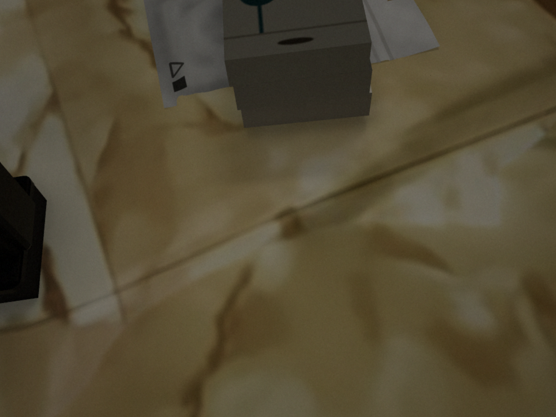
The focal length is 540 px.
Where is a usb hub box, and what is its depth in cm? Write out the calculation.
Position in the image: (347, 84)
Opposite edges: (236, 103), (371, 77)
Size in pixels = sqrt((371 - 236)^2 + (103 - 77)^2) = 137 px
True size: about 6.8 cm
Distance = focal length * true size / size in pixels = 540 * 6.8 / 137 = 26.8 cm
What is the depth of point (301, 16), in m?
0.26
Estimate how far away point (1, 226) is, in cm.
23.6
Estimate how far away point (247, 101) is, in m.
0.28
